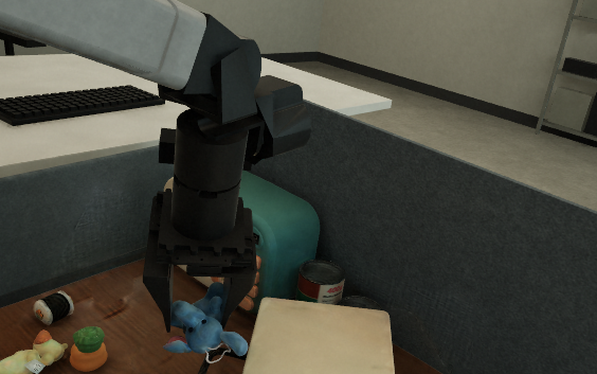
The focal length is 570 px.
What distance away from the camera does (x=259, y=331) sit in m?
0.596

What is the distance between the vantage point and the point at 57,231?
0.833 meters

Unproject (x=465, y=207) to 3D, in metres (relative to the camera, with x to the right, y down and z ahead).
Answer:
(0.195, 0.024, 0.641)

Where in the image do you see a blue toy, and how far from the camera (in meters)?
[200,341], 0.530 meters

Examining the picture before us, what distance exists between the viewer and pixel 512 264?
0.614m

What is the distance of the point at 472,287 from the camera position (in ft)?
2.152

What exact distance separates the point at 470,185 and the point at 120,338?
1.517ft

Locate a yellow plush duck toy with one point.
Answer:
[14,366]

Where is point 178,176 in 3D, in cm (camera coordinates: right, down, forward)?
(-9.7, -0.8, 48.3)

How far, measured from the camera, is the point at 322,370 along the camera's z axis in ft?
1.799

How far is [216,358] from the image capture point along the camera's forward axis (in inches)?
27.55

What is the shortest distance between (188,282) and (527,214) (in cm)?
49.3

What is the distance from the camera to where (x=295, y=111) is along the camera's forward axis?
1.692 ft

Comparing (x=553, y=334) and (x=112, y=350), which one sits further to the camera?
(x=112, y=350)

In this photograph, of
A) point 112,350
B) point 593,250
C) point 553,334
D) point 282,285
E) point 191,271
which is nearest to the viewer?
point 191,271

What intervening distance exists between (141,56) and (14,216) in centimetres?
50.3

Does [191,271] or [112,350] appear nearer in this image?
[191,271]

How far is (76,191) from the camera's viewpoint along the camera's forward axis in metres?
0.851

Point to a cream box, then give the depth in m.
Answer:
(328, 354), 0.571 m

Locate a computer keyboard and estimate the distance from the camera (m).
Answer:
[79,105], 1.281 m

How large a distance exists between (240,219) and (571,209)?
33.4cm
